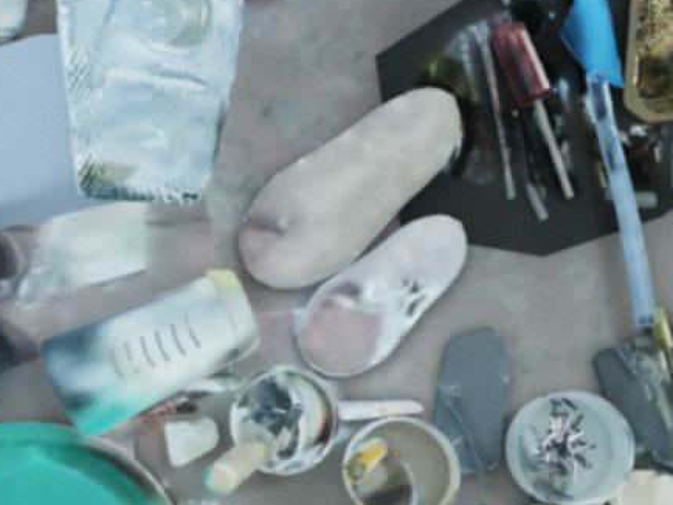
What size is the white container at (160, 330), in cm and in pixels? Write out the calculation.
Actual size ≈ 14.4 cm
Opposite edges: (56, 393), (252, 311)
Apparent size = √((252 - 56)² + (393 - 311)²) = 212 px
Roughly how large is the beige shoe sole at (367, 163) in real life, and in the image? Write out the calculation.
Actual size ≈ 20.0 cm
Opposite edges: (255, 277), (442, 89)
Apparent size = √((442 - 255)² + (277 - 89)²) = 265 px
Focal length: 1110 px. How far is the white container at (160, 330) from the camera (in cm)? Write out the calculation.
Distance from the camera = focal length × actual size / apparent size = 1110 × 14.4 / 212 = 75.4 cm
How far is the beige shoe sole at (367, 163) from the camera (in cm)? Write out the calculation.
Distance from the camera = focal length × actual size / apparent size = 1110 × 20.0 / 265 = 83.8 cm
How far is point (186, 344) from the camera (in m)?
0.777
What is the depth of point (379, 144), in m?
0.834
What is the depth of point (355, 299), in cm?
82.6
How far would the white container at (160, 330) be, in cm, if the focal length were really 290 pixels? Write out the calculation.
Distance from the camera = focal length × actual size / apparent size = 290 × 14.4 / 212 = 19.7 cm
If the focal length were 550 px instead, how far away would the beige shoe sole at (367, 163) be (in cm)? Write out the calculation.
Distance from the camera = focal length × actual size / apparent size = 550 × 20.0 / 265 = 41.5 cm
